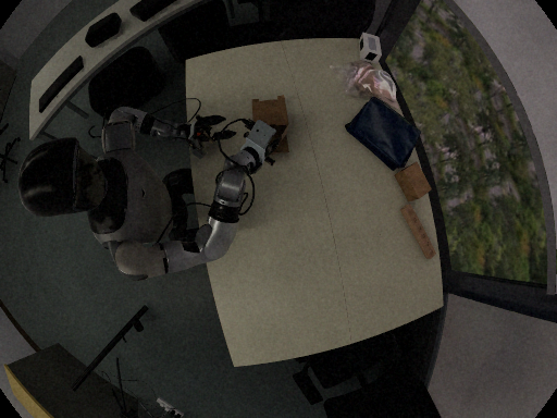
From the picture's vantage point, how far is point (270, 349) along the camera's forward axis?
0.63 meters

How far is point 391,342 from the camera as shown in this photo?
1254 mm

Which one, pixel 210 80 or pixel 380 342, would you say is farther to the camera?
pixel 380 342

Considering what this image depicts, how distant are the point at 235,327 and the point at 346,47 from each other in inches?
44.17

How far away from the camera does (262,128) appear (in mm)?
479

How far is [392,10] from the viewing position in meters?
0.70

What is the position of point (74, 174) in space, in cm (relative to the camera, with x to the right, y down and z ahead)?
(-26.4, -4.4, 20.9)

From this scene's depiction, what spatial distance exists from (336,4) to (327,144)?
66.8 cm

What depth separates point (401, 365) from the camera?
3.361 feet

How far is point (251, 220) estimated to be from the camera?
0.67 meters

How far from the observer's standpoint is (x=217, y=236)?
1.503ft

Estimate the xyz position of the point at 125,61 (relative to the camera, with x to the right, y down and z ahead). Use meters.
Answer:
(-1.102, -1.062, 1.138)

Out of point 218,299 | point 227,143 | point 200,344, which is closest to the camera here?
point 218,299

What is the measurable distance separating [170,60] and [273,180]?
1824mm

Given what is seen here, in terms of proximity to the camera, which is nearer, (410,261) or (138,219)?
(138,219)

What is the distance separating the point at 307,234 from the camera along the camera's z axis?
668 mm

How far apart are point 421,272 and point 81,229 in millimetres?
2301
